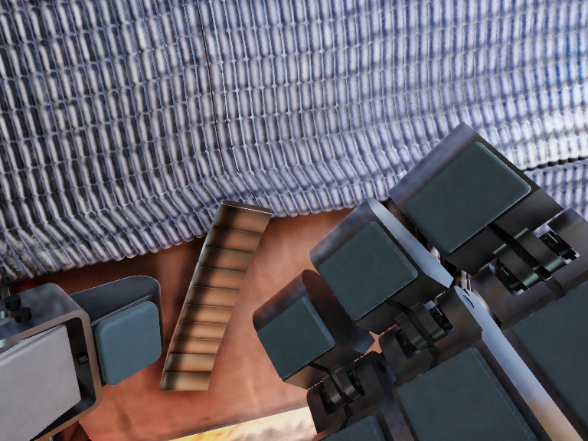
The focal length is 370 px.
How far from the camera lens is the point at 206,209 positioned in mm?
115

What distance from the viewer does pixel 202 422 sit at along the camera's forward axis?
15.1 centimetres

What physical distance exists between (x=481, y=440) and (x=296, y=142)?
86 millimetres

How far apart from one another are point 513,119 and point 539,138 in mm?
12

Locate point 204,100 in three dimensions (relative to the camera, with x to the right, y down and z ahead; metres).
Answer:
(-0.026, -0.035, 0.107)

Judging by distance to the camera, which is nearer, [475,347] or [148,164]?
[475,347]

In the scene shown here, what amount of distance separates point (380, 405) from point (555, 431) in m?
0.036

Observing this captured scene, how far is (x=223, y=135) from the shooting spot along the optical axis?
11.0cm

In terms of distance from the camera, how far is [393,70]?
117 millimetres

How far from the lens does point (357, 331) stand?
0.118m

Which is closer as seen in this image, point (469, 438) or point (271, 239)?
point (469, 438)

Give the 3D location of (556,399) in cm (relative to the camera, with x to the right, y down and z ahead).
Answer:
(4.8, 3.3, 7.4)

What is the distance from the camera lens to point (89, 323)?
0.097m

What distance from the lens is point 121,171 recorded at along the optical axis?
10.9 cm

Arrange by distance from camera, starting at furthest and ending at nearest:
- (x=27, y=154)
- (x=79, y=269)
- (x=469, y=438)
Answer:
(x=79, y=269), (x=27, y=154), (x=469, y=438)

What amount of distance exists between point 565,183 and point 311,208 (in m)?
0.090

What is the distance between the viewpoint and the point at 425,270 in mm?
98
